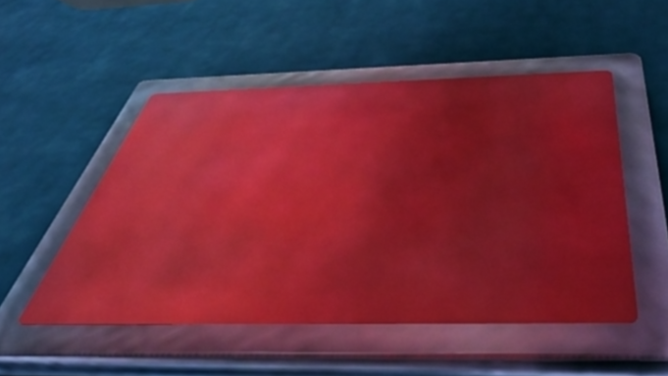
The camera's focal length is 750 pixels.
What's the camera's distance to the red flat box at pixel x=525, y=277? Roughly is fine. ~13 centimeters.
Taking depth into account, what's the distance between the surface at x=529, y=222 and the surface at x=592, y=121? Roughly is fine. ~3 centimeters.
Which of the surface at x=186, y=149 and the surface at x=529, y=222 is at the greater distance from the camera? The surface at x=186, y=149.
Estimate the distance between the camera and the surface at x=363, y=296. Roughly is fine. ~13 centimeters.
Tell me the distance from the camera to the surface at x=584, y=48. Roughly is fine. ~18 centimeters.
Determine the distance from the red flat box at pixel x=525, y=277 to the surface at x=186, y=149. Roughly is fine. ~9 centimeters.
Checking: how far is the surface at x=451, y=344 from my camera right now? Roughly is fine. ~12 centimeters.
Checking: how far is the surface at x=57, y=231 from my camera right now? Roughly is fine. ~17 centimeters.
